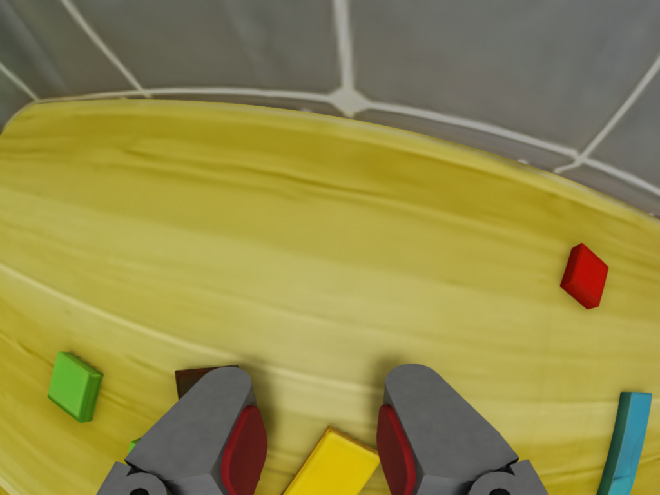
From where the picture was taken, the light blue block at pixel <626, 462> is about 0.113 m away.
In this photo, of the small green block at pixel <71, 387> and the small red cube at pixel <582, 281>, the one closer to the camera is the small green block.
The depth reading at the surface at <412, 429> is 0.081 m.
